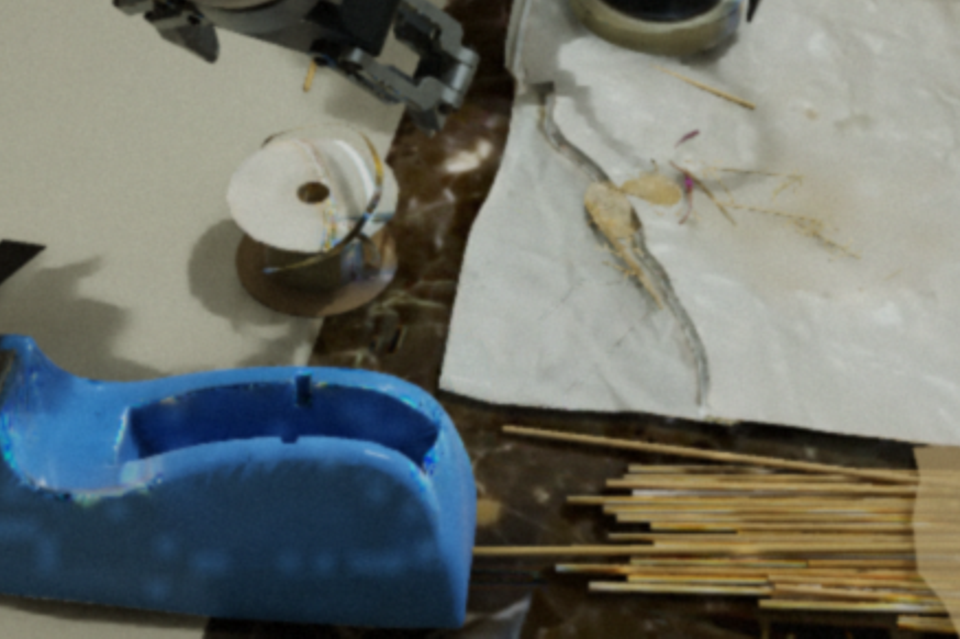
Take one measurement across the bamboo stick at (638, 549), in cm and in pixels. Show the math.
Real span: about 17.4 cm
Edges: (472, 551), (916, 547)
Apparent span = sqrt((916 - 472)^2 + (551 - 547)^2) = 444 px
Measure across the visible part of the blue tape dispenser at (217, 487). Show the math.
Real span: about 9.9 cm
Edges: (204, 616), (229, 369)
Apparent span = sqrt((229 - 204)^2 + (616 - 369)^2) = 248 px
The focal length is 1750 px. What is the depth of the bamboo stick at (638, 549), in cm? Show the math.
Depth = focal length * real span / apparent span = 1750 * 17.4 / 444 = 68.6 cm
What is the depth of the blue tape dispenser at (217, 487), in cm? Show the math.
Depth = focal length * real span / apparent span = 1750 * 9.9 / 248 = 69.9 cm
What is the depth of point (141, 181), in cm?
87.0
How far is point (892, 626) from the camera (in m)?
0.68
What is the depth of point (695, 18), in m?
0.92
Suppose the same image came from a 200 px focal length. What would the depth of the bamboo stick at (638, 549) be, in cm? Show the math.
Depth = focal length * real span / apparent span = 200 * 17.4 / 444 = 7.8 cm
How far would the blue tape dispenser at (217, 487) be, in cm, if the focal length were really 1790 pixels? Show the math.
Depth = focal length * real span / apparent span = 1790 * 9.9 / 248 = 71.5 cm
